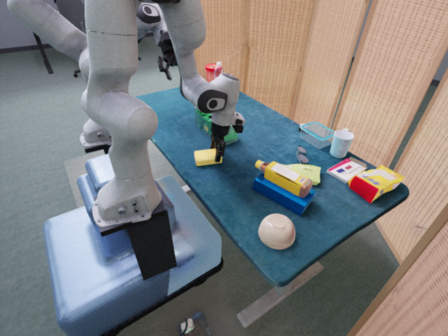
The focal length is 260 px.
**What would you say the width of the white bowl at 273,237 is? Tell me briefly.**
Roughly 10.8 centimeters.

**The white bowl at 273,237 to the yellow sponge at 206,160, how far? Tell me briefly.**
Close to 44.2 centimeters.

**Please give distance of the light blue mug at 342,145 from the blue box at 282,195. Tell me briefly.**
roughly 41.1 centimeters

